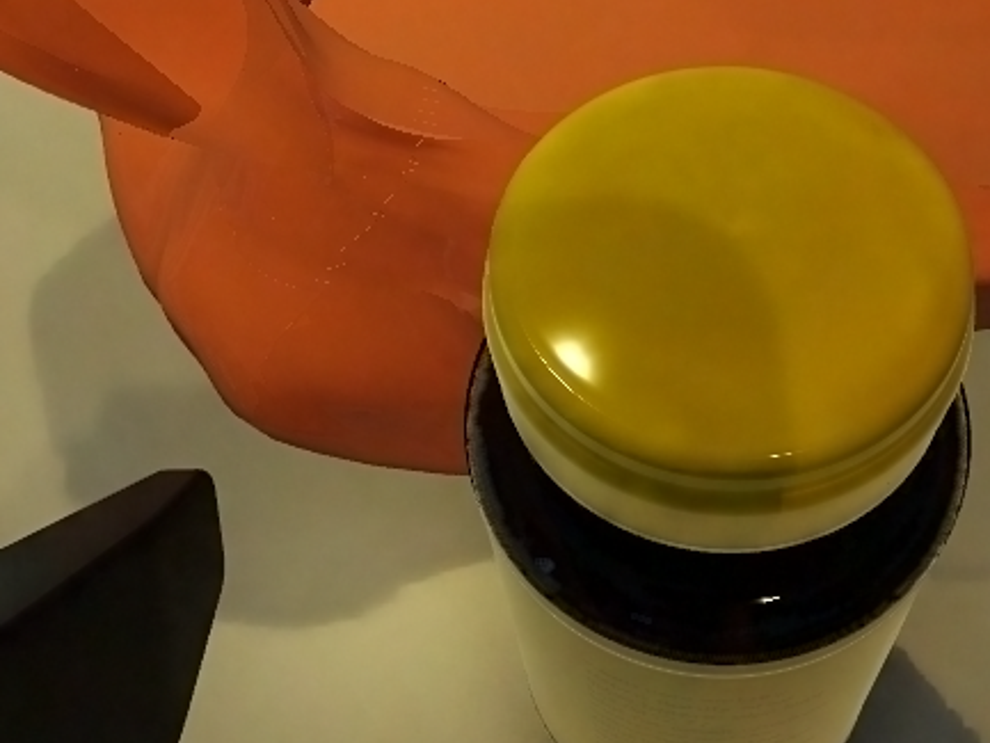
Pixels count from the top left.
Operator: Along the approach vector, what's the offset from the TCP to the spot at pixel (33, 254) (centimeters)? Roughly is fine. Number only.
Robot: 13
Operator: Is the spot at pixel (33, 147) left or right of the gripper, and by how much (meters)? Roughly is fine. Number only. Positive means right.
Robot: -0.12
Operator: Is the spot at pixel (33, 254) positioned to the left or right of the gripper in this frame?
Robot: left
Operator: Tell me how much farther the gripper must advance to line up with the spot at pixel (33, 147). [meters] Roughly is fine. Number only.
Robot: 0.15
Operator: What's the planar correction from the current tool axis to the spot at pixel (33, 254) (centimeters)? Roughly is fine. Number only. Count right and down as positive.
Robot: [-12, 2]
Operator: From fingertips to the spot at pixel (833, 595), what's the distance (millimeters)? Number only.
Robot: 15
